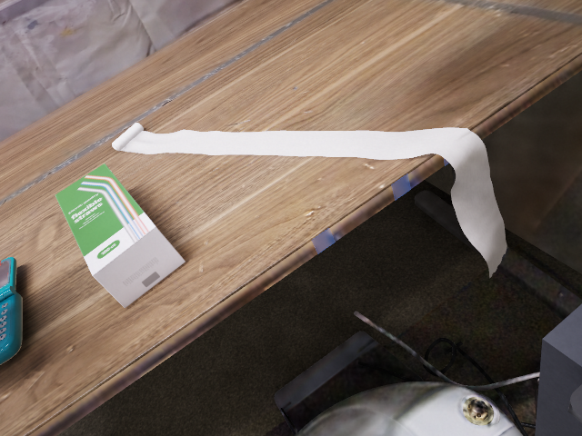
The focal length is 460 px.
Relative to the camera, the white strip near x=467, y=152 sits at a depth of forty-seven centimetres.
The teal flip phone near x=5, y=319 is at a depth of forty-eight centimetres.
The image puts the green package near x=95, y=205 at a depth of fifty-one centimetres.
